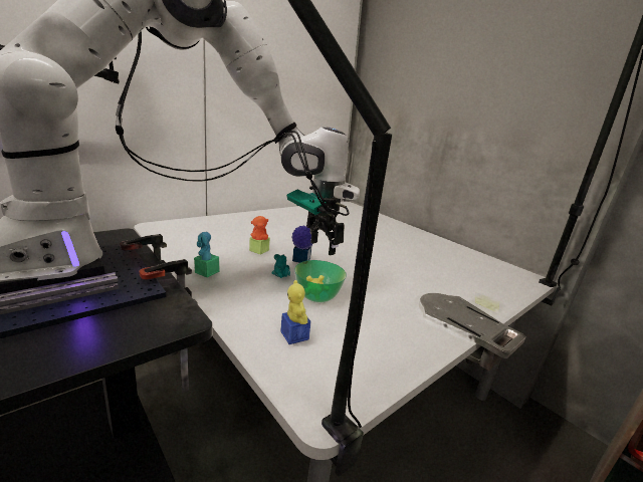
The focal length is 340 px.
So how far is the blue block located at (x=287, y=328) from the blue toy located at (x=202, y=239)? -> I get 40 centimeters.
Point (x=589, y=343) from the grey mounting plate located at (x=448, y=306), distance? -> Just about 82 centimeters.
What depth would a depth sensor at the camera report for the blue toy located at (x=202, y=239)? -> Its depth is about 98 centimeters.
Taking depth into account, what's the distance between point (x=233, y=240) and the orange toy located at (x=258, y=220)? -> Somewhere around 19 centimeters.
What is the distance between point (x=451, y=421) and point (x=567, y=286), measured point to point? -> Straight line: 70 centimeters.
